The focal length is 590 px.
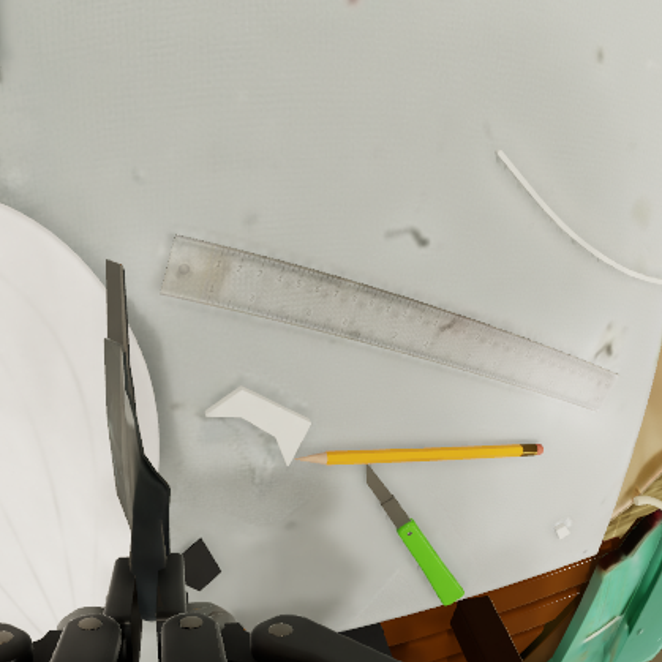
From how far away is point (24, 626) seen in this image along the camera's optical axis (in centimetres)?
31.7

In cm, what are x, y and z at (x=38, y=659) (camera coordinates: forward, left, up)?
(9.4, 5.6, -6.6)

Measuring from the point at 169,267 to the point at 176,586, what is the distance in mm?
172

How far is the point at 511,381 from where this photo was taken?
14.05 inches

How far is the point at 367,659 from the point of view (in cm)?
9.7

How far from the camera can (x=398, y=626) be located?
69.8 cm

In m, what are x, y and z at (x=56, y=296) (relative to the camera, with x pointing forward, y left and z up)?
(0.243, 0.121, 0.018)

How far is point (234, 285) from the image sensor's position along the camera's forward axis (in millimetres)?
281

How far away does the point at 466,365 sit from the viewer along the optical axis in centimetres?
34.2

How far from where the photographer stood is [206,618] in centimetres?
11.0

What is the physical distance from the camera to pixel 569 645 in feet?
2.590
